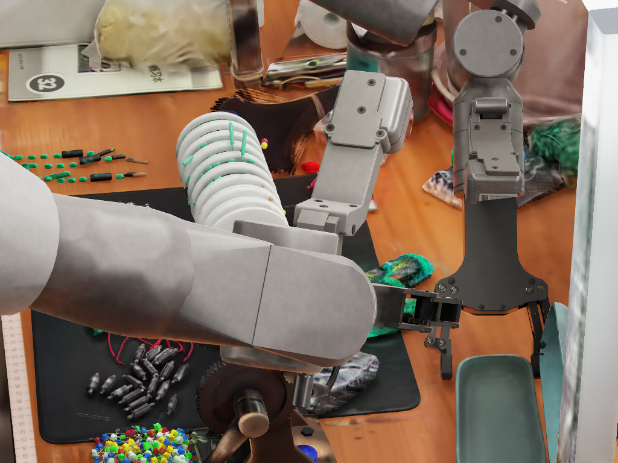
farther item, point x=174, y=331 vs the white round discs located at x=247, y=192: The white round discs located at x=247, y=192
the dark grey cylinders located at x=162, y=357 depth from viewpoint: 1.78 m
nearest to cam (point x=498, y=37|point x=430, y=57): Point x=498, y=37
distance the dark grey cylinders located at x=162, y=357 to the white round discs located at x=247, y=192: 0.19 m
